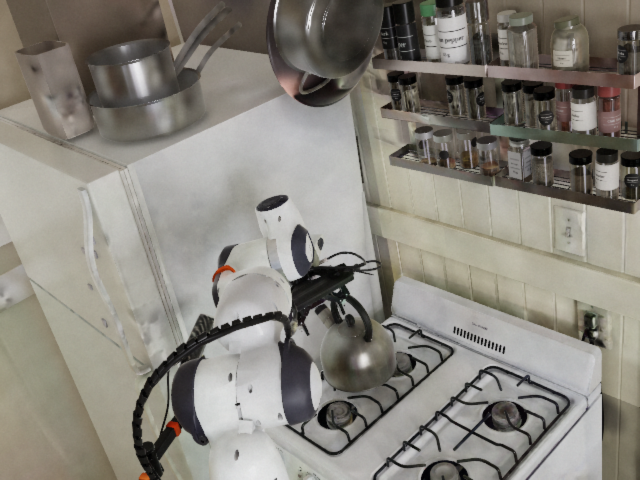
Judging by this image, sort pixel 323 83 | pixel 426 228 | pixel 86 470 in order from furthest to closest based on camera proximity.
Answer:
pixel 86 470 → pixel 426 228 → pixel 323 83

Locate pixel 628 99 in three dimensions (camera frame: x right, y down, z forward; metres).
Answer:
(0.585, -0.266, 1.330)

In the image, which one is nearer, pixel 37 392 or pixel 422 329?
pixel 422 329

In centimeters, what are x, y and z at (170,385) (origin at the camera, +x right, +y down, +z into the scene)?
(-35.0, 34.0, 164.2)

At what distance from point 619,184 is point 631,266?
0.196 meters

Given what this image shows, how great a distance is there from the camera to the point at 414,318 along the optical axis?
195.7 cm

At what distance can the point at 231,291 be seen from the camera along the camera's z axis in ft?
3.448

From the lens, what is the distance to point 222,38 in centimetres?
166.3

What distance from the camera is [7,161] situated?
1.682 m

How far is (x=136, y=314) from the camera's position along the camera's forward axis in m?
1.521

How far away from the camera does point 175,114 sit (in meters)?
1.505

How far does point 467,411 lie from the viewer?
1.676m

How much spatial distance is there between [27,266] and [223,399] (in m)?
1.285

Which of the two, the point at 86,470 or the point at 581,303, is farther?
the point at 86,470

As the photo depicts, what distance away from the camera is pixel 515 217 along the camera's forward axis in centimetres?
167.3

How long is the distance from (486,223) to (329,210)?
406 mm

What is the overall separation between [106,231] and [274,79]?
1.958 feet
